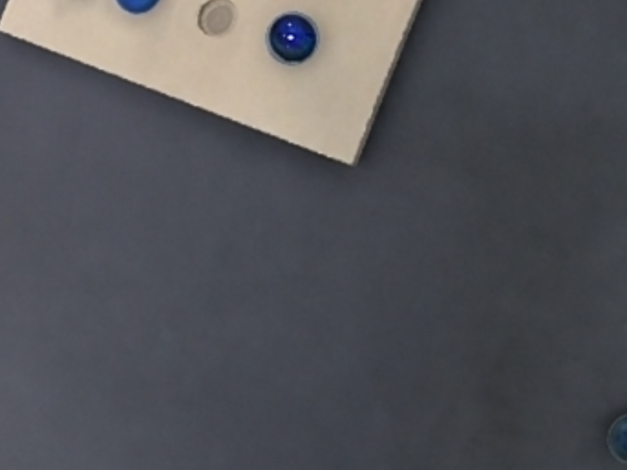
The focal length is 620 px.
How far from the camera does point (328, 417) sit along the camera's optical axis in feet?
0.543

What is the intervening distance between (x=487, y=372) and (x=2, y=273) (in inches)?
6.00

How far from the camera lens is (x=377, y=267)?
0.160 m

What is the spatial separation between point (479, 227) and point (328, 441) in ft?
0.236

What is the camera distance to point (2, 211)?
0.185 metres

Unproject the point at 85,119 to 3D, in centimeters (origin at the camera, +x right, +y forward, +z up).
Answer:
(-7.0, 17.7, 3.3)

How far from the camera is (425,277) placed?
157mm

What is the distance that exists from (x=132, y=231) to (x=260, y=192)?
41 mm

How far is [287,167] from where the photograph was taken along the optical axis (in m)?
0.164

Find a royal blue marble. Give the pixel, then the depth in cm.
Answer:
(289, 37), 14.3 cm

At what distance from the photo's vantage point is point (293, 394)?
6.58 inches

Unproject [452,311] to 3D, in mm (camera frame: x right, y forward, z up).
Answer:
(36, 156, -20)

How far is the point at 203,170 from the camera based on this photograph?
0.169 metres

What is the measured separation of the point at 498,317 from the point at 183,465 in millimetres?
102

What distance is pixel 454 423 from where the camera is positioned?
0.158 metres
